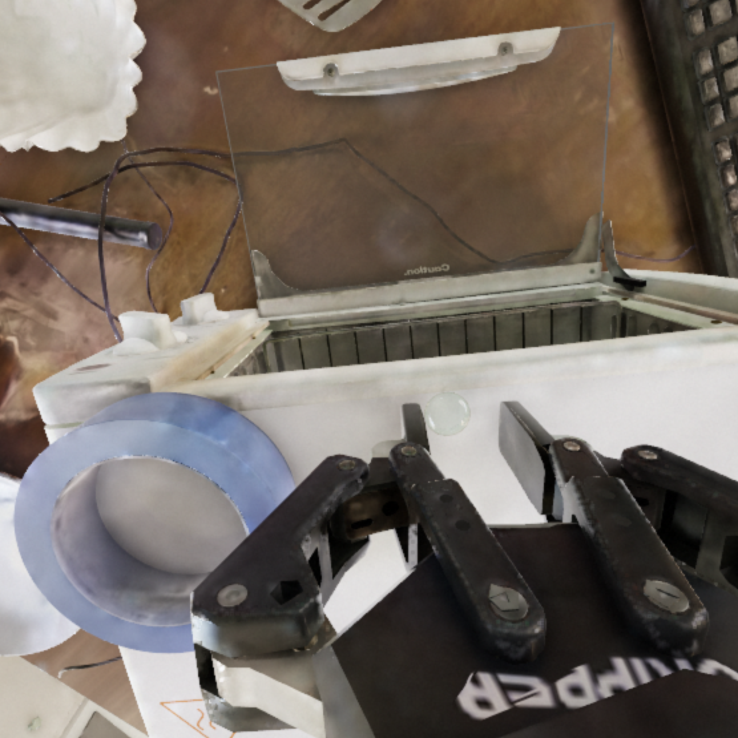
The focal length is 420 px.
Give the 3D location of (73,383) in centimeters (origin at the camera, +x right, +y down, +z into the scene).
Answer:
(-12.5, 0.6, 17.9)

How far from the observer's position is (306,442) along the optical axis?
0.183 metres

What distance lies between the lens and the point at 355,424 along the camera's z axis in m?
0.180

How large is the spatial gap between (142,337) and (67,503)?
0.299ft

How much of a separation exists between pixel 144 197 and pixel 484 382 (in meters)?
0.323

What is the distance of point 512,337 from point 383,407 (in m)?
0.209

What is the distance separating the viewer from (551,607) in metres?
0.075

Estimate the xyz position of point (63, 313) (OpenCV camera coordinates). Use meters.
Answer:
(-0.271, -0.050, 0.371)

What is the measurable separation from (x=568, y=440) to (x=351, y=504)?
0.219 ft

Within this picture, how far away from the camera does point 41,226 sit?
11.92 inches

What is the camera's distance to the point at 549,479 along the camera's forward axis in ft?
0.405

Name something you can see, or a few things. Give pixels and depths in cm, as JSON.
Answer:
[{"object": "blue tape roll", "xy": [64, 504], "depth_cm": 16.8}, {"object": "glass drop", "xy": [448, 418], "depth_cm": 17.0}, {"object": "long dark pole", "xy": [24, 217], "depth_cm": 29.9}]

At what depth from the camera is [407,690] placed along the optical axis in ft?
0.205

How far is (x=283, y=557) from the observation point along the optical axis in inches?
3.37

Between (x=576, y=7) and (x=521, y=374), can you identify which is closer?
(x=521, y=374)

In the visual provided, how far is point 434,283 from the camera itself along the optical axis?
0.331 meters

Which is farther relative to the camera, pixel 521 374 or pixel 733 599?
pixel 521 374

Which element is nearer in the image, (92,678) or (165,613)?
(165,613)
